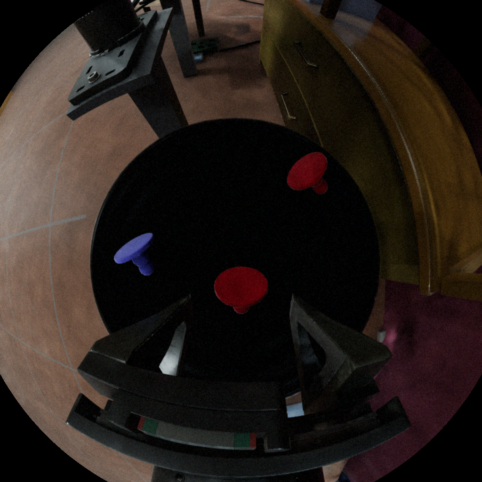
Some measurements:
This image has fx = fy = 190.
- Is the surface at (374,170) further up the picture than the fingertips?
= yes
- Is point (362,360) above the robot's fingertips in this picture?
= no
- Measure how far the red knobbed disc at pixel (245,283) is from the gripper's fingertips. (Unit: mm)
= 20
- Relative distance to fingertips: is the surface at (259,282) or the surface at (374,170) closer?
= surface at (259,282)
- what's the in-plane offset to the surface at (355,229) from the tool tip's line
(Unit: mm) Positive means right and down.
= (+114, -34)
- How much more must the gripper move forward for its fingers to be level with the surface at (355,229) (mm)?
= 61
